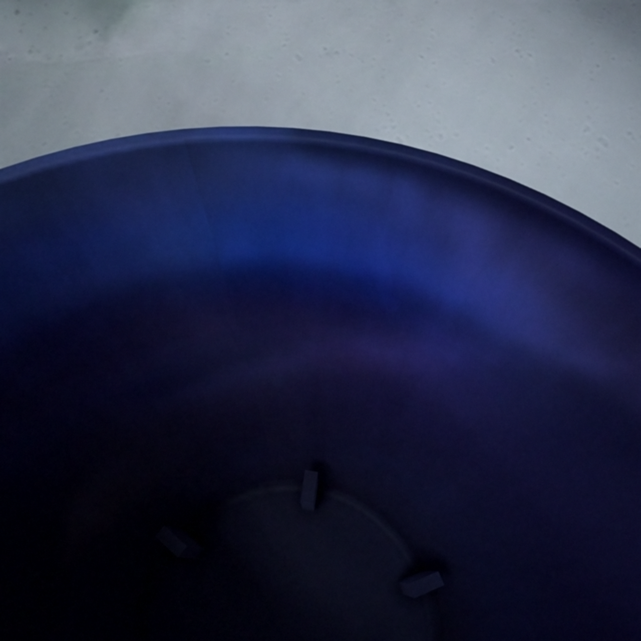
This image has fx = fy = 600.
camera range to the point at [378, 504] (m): 0.10
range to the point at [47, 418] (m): 0.06
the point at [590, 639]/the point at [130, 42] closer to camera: point at [590, 639]
